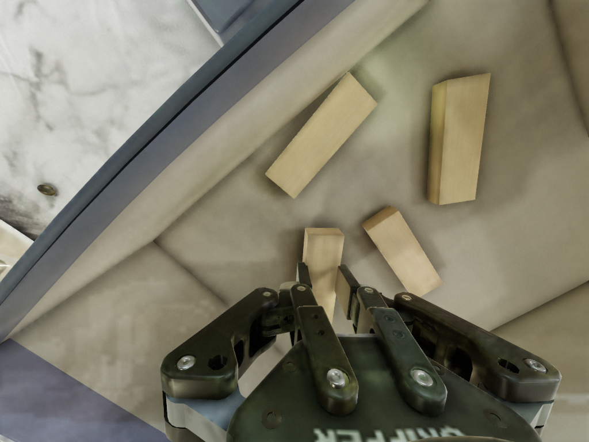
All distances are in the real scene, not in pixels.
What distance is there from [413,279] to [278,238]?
0.364ft

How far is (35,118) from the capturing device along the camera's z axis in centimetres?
14.5

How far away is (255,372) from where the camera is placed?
0.173 metres

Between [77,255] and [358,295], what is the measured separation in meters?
0.116

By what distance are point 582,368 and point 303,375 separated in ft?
0.770

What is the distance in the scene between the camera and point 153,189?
0.230ft

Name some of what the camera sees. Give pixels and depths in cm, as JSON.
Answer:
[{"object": "wooden block", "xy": [299, 169], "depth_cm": 14.3}]

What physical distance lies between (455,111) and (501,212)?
9.5 cm

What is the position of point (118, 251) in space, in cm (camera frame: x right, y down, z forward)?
(-8.3, 1.4, 10.5)

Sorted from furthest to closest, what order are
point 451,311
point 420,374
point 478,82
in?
point 451,311 → point 478,82 → point 420,374

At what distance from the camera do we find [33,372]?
0.269 feet

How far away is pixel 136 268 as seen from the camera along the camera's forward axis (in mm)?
145

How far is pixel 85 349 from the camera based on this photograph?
3.89 inches

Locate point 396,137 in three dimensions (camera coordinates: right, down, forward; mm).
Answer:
(70, -57, 153)

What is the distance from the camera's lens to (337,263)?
0.520 ft

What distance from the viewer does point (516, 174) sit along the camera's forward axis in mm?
164

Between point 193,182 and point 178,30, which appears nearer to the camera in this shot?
point 193,182

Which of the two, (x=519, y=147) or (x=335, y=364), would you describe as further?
(x=519, y=147)
